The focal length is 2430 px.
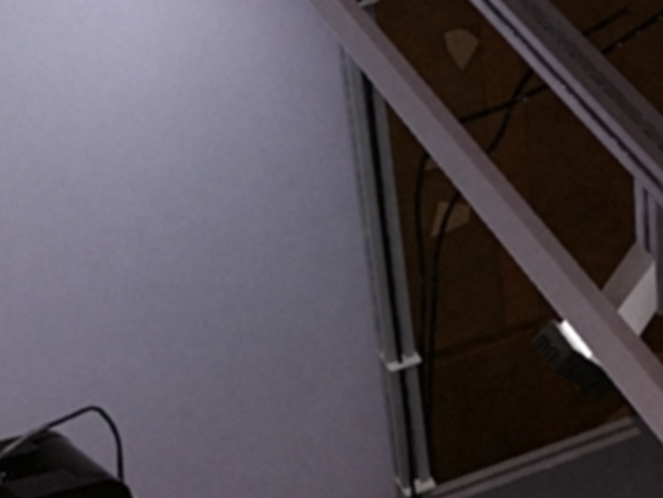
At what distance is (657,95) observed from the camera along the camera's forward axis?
116.56 inches

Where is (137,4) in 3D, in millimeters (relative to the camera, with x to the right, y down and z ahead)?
(-166, -209, 2082)

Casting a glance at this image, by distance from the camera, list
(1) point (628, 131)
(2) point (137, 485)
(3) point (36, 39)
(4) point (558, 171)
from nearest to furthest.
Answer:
(1) point (628, 131) < (3) point (36, 39) < (2) point (137, 485) < (4) point (558, 171)

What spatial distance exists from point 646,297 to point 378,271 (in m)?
0.71

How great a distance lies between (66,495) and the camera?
6.316 ft

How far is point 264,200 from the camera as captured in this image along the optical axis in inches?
88.04

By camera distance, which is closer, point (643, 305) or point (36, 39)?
point (643, 305)

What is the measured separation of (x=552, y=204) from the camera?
9.818ft

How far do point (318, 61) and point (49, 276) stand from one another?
0.31m

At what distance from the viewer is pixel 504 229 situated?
154.0 cm

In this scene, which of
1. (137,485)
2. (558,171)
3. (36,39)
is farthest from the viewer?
(558,171)

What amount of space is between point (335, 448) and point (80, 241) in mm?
388

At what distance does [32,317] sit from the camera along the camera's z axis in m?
2.21

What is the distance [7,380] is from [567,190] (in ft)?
3.20

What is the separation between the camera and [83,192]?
2.16 metres

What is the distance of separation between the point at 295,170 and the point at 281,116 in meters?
0.06

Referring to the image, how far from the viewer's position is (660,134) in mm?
1563

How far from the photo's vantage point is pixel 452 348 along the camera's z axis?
3.07m

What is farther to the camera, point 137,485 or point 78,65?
point 137,485

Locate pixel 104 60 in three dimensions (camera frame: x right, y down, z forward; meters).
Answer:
(-0.196, -0.163, 2.099)

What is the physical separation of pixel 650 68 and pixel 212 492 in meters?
0.87

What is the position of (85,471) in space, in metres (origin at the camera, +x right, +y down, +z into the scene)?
(-0.198, 0.179, 1.956)
